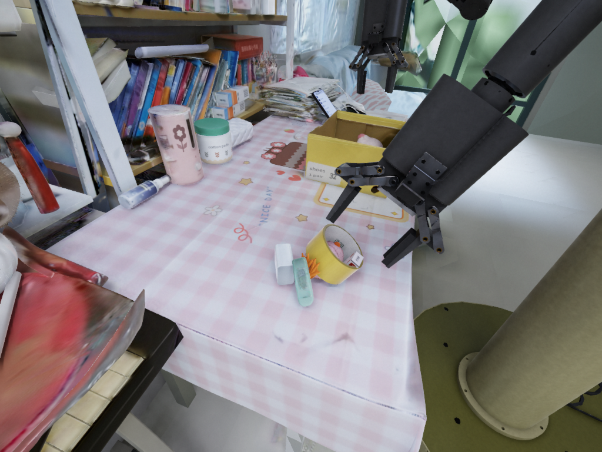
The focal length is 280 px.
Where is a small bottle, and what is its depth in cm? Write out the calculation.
Pixel: (144, 189)
Edges: (120, 204), (171, 177)
Span in the image = sqrt((171 - 120)^2 + (204 - 177)^2) = 58 px
Actual span: about 12.4 cm
Distance from the camera = focal length * actual span / span in the image = 280 * 12.4 / 58 = 59.9 cm
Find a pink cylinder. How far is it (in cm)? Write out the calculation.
Pixel: (174, 145)
Edges: (167, 104), (184, 184)
Span in the image = sqrt((184 - 167)^2 + (184 - 104)^2) = 82 px
Actual span: about 17.7 cm
Distance from the camera = focal length * actual span / span in the image = 280 * 17.7 / 82 = 60.4 cm
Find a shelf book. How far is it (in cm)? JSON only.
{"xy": [165, 96], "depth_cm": 72.4}
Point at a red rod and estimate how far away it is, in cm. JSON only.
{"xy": [31, 176], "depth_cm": 41.7}
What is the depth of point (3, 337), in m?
0.272
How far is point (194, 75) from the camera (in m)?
0.804
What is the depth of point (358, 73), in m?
0.703
